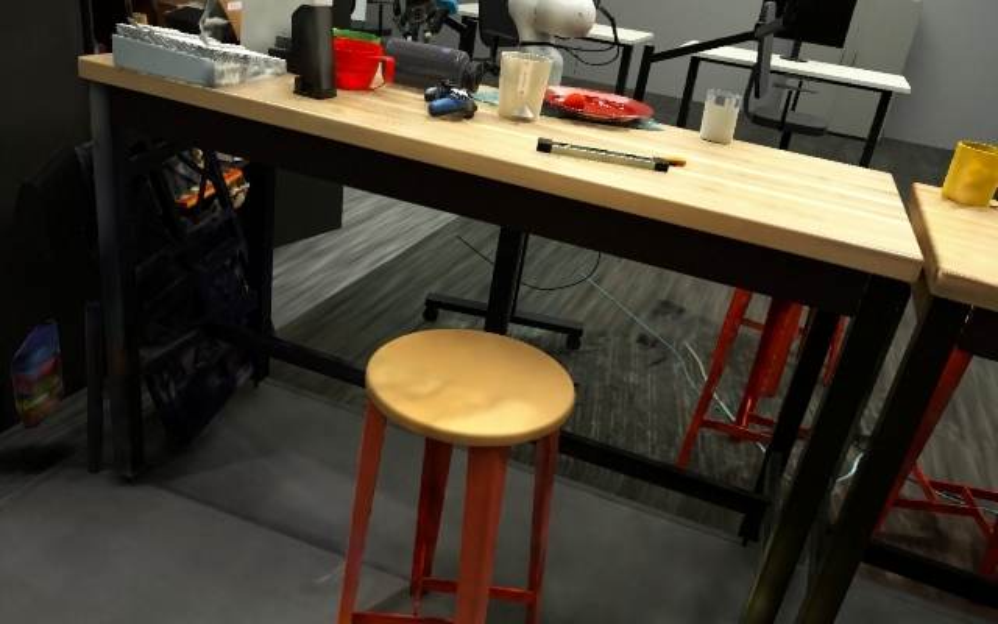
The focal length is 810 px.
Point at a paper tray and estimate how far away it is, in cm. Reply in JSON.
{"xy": [197, 70], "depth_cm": 144.5}
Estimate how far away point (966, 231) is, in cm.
132.5
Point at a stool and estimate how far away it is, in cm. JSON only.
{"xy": [774, 322], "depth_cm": 228.1}
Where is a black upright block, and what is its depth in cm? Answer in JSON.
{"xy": [320, 83], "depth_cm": 147.8}
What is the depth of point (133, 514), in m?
1.87
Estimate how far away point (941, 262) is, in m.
1.15
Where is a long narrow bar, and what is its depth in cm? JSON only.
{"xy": [608, 155], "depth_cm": 137.5}
